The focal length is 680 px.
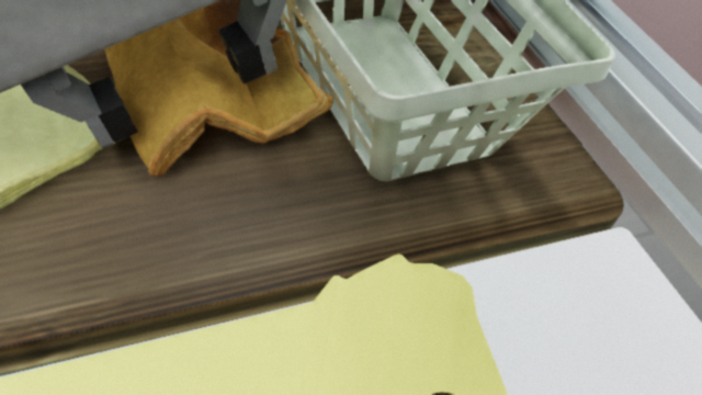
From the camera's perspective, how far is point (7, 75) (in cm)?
20.6

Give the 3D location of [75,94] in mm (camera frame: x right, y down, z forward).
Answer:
(-96, -36, 237)

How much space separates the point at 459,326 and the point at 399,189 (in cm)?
16.8

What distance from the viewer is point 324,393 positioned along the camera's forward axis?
0.344 feet

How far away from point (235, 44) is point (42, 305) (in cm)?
11.5

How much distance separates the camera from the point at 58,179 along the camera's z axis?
0.259 metres

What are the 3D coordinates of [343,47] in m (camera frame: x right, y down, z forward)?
(-0.002, -0.051, 0.234)

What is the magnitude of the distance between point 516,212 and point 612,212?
0.044m

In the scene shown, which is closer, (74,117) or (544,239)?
(74,117)

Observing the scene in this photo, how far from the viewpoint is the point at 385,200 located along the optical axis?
277mm

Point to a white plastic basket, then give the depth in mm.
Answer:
(350, 64), 231 mm

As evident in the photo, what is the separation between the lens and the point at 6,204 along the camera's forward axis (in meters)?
0.246

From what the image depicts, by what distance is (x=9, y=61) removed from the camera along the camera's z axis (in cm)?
20.3

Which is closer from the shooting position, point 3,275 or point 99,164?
point 3,275

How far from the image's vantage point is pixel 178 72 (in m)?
0.263

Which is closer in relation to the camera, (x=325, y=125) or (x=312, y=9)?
(x=312, y=9)

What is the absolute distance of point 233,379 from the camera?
104mm

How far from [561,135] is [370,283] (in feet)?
0.745
